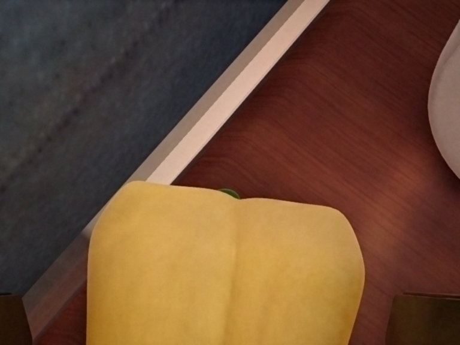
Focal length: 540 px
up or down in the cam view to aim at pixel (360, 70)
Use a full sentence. In the gripper's camera frame, the direction toward pixel (360, 70) is up.
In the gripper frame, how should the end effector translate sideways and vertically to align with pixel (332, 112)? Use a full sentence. To line the gripper up with pixel (332, 112) in its own frame, it should move 2.8 cm to the right and 1.4 cm up.
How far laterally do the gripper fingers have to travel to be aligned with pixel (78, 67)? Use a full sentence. The side offset from the fingertips to pixel (78, 67) works out to 3.1 cm to the left.
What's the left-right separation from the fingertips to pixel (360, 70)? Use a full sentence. Taken left-right from the claw, pixel (360, 70) is located 3.6 cm to the right.
